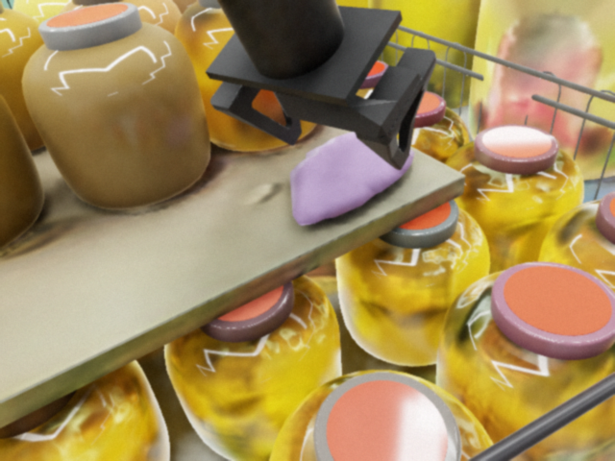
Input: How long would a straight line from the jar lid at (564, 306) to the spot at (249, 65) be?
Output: Roughly 235 mm.
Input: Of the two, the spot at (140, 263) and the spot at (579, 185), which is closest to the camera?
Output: The spot at (140, 263), by the look of it.
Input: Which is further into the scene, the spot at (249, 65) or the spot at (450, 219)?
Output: The spot at (450, 219), it's more distant.
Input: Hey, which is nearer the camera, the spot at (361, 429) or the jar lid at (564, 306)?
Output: The spot at (361, 429) is nearer.
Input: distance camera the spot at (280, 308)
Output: 326 mm from the camera.
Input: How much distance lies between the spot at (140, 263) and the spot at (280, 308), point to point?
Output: That's roughly 101 mm.
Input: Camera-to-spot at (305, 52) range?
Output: Roughly 269 mm from the viewpoint.
